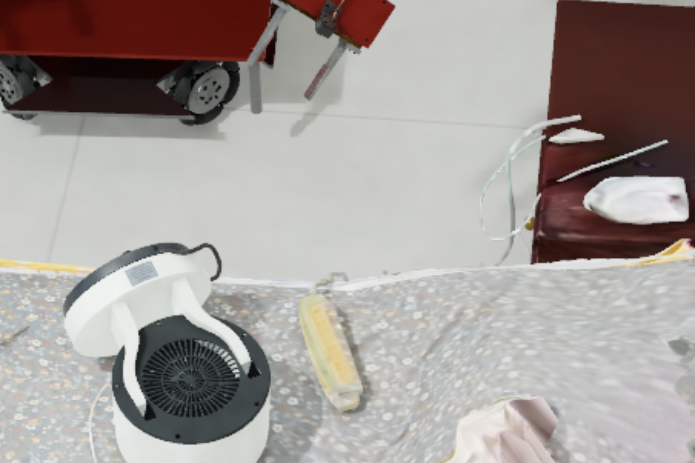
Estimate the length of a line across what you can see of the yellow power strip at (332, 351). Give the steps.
Physical size ≈ 5.3 cm
Edges: (310, 359), (348, 346)
Apparent size = √((348 - 310)² + (359 - 346)²) = 40 px
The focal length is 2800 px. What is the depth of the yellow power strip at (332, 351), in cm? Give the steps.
Depth = focal length · physical size / apparent size = 2800 · 5.3 / 40 = 371.0 cm
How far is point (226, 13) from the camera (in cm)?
460.3
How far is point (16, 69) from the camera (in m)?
4.71
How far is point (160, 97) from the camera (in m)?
4.66
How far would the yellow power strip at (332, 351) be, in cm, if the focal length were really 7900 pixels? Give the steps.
Depth = focal length · physical size / apparent size = 7900 · 5.3 / 40 = 1046.8 cm
